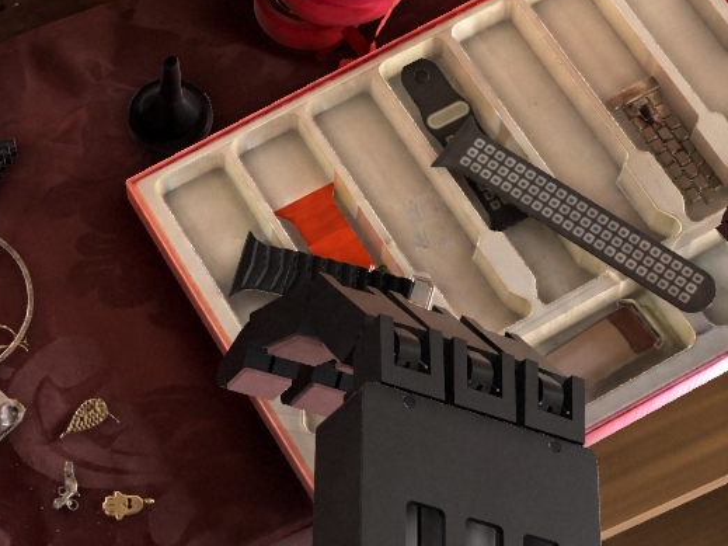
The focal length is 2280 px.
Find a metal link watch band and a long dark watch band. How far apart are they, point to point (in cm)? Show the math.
Metal link watch band: at (685, 171), depth ≈ 115.7 cm
Long dark watch band: at (490, 163), depth ≈ 114.2 cm
Offset in the image plane ≈ 10.0 cm
Depth offset = 115.7 - 114.2 = 1.5 cm
Straight-line distance = √(offset in the image plane² + depth offset²) = √(10.0² + 1.5²) = 10.1 cm
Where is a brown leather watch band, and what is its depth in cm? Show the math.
Location: (612, 334)
Edge pixels: (589, 326), (620, 368)
Size in the image = √((620 - 589)² + (368 - 326)²) = 52 px
Physical size ≈ 2.6 cm
Distance = focal length × physical size / size in the image = 2280 × 2.6 / 52 = 114.0 cm
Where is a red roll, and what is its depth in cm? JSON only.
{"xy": [305, 4], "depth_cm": 116.7}
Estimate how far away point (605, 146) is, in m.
1.166
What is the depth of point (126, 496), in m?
1.090
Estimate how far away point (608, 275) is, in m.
1.118
